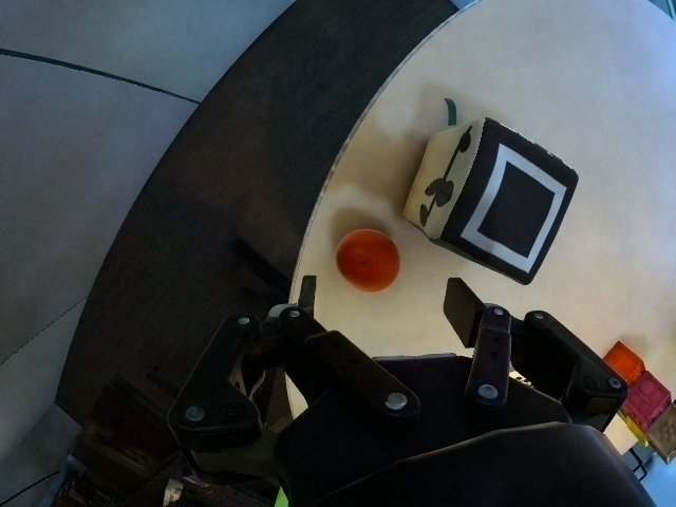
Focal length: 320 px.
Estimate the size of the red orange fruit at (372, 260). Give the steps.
Physical size ≈ 4.6 cm
Endpoints: (335, 260), (400, 260)
Size in the image = 400 - 335 = 65 px
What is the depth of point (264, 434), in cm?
7.4
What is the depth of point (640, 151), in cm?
22.5
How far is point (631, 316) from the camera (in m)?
0.290
